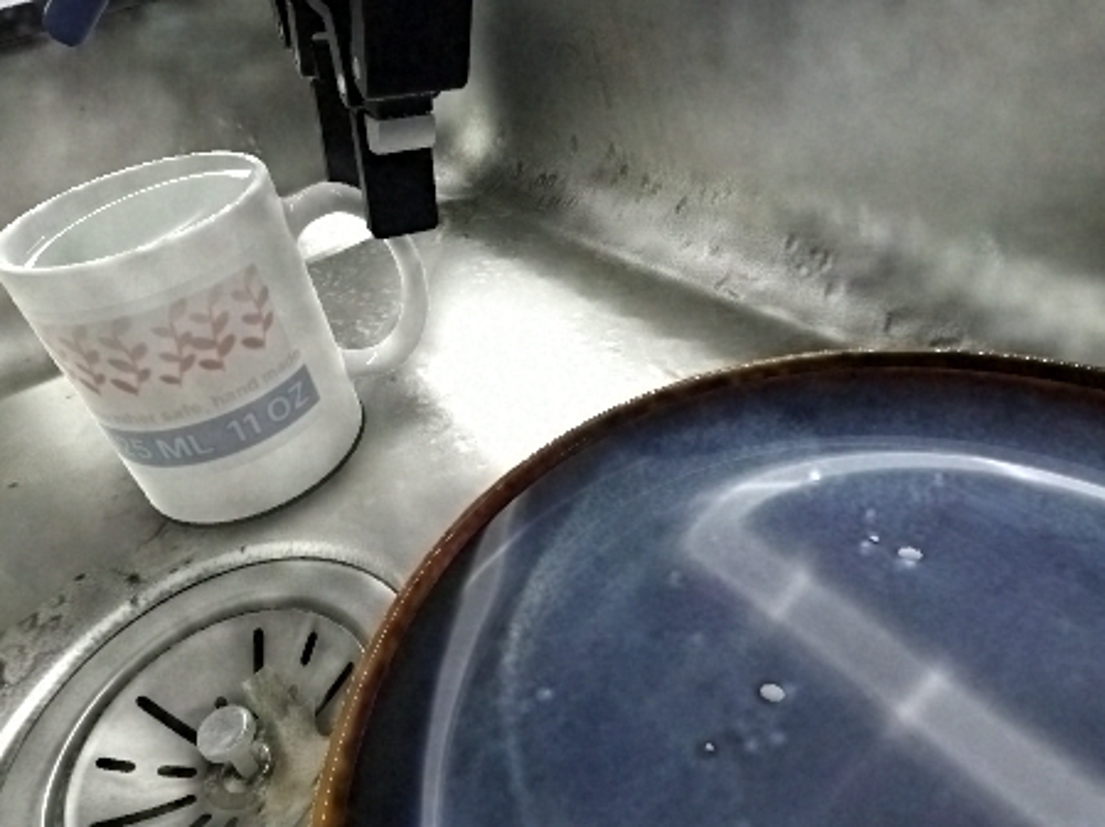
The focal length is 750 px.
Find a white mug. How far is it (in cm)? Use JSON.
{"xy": [102, 274], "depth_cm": 19.2}
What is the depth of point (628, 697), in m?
0.156
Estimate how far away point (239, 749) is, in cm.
19.3
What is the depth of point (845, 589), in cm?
16.6
